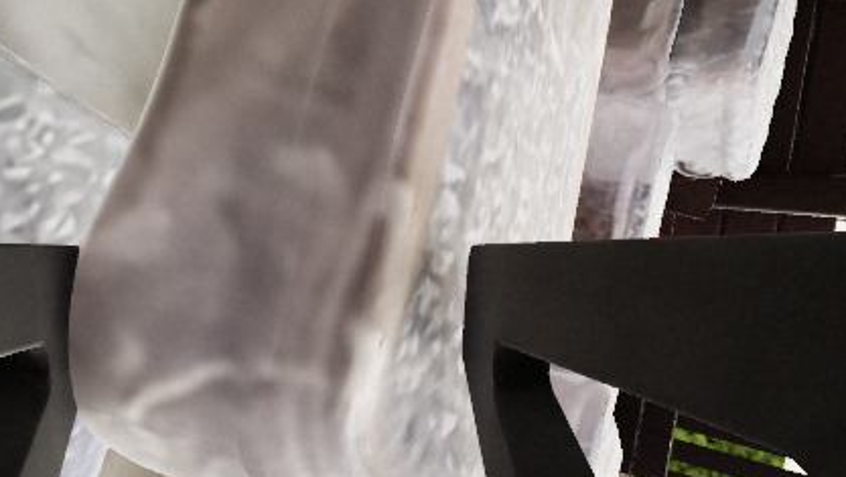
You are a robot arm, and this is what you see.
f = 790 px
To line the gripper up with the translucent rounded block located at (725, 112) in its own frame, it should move 20.6 cm to the right and 3.5 cm down.
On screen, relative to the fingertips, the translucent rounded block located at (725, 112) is higher.
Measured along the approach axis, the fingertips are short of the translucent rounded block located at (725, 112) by 29.1 cm.
